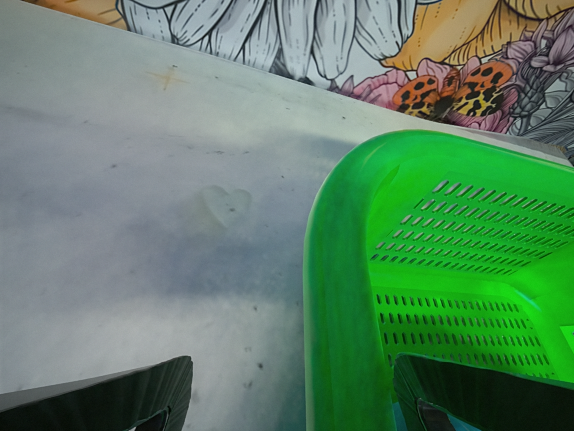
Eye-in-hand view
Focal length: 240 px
### How much distance separates the camera from the green plastic basket at (354, 333)? Reply in plain English.
The green plastic basket at (354, 333) sits about 4.8 cm away.

### Find out if the surface at (246, 24) is farther than 20 cm from the camera
Return a boolean.
true

### The surface at (495, 303) is how far from the camera? Reply in plain English.
It's 19.1 cm away.

### How far off is the surface at (355, 86) from whoever took this picture? Reply in plain English.
Its depth is about 30.7 cm.

### I need to know which is nearer the camera, the surface at (382, 214) or the surface at (549, 421). Reply in plain English.
The surface at (549, 421), by the look of it.

### Can you tell how far the surface at (20, 259) is from the camera? Reply in plain English.
Approximately 12.1 cm.

